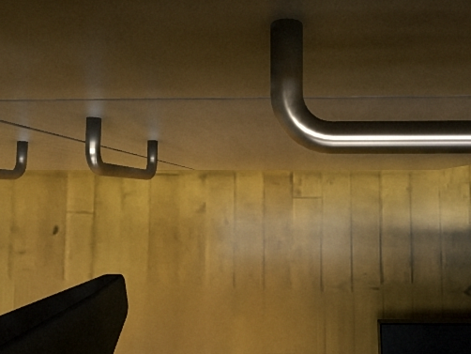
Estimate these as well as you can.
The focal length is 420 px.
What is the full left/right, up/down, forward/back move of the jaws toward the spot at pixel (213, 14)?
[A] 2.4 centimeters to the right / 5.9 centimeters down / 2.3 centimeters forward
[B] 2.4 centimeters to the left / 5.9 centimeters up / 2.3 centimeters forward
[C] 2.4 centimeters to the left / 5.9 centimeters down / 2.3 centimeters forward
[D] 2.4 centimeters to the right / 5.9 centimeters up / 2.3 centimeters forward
B
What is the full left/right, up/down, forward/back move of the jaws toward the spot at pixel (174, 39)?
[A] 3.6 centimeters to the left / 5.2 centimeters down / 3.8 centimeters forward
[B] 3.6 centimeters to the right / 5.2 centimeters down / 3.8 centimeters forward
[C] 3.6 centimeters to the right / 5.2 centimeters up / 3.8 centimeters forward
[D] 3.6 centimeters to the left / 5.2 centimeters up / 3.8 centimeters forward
D
